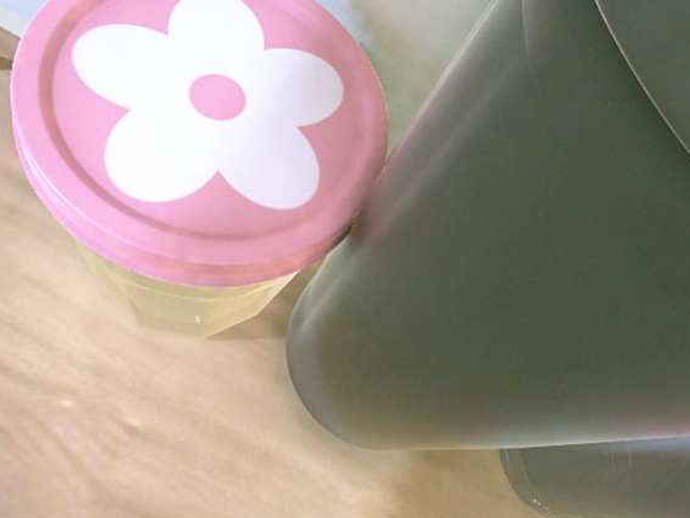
distance from pixel (400, 107) to pixel (108, 133) (metres)? Answer in JSON.
Answer: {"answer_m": 0.095}
From this vantage point, how far off is pixel (620, 330) (metres)? Answer in JSON.
Answer: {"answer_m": 0.065}
How far from the camera would you say pixel (108, 133) is (metres)? Answer in JSON.
Answer: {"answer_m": 0.115}
between pixel (22, 151) and pixel (137, 380) which is further from camera
Answer in JSON.
Answer: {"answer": "pixel (137, 380)"}
How far off is pixel (73, 442) from whoever took this picture (metres)? Answer in JSON.
Answer: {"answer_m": 0.175}
